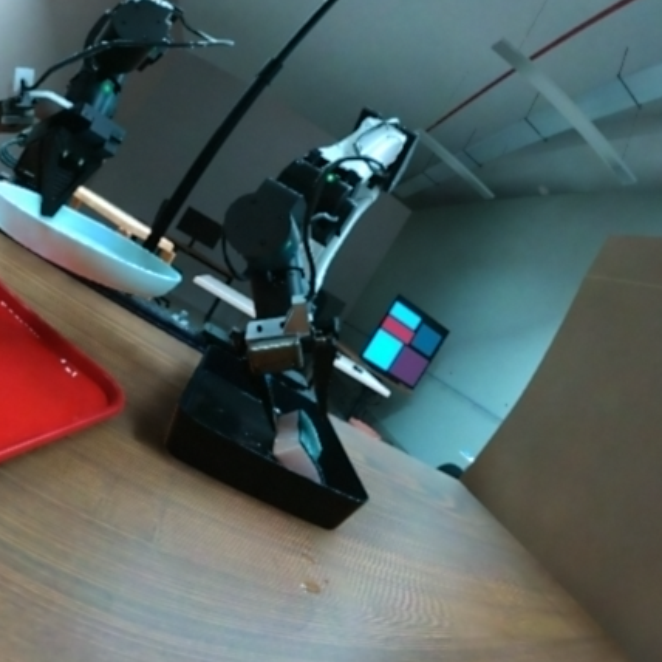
[INFO] the spot at pixel (70, 107) depth (from camera): 28 cm
[INFO] the white plate at (64, 240) observed depth: 20 cm
[INFO] the white plate at (64, 240) → the spot at pixel (70, 107) length: 19 cm
[INFO] the spot at pixel (88, 593) range from camera: 13 cm
[INFO] the spot at pixel (266, 288) distance to camera: 38 cm
[INFO] deeper object, the spot at pixel (88, 169) vs the spot at pixel (16, 542): the spot at pixel (88, 169)
[INFO] camera-to-spot at pixel (624, 245) distance: 78 cm
[INFO] the spot at pixel (242, 418) z-depth: 44 cm
